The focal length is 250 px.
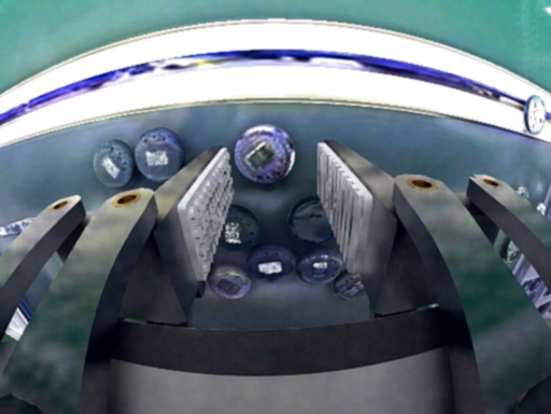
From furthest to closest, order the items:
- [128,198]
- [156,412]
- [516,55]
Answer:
[516,55]
[128,198]
[156,412]

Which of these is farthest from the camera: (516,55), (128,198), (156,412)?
(516,55)

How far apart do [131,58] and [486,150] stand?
210 mm

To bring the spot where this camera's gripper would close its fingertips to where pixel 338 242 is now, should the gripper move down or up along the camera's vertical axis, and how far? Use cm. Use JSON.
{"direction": "down", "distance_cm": 2.5}

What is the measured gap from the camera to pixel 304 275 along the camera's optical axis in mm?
145

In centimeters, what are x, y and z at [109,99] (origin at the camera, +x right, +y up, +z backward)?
(-8.7, 5.6, -10.4)

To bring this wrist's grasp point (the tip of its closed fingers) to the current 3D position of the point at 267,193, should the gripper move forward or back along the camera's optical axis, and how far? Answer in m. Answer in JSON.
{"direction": "forward", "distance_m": 0.029}

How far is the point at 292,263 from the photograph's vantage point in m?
0.142

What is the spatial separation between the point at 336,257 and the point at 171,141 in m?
0.108

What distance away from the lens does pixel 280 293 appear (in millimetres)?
163

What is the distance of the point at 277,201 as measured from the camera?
5.21 inches

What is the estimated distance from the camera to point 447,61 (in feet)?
0.313

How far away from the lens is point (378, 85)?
0.341 ft

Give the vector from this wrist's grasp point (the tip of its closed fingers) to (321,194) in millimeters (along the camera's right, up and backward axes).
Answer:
(18, -10, 5)

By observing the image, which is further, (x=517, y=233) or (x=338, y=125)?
(x=338, y=125)

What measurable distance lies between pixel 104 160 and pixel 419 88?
0.551ft

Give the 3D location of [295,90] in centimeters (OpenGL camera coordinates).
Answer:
(0.9, 5.3, -10.6)

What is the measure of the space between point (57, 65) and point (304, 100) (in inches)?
5.73

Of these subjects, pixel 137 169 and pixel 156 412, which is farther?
pixel 137 169

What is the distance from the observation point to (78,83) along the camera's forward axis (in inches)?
4.00

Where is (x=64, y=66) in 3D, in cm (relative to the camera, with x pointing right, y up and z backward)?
(-12.1, 8.0, -9.1)

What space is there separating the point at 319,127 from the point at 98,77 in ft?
0.407

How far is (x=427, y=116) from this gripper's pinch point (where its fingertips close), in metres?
0.088

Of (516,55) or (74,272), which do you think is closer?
(74,272)

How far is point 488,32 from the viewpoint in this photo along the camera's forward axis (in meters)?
0.085

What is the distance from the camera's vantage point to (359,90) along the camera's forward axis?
0.346 ft

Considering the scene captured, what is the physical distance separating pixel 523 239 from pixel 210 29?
0.421ft
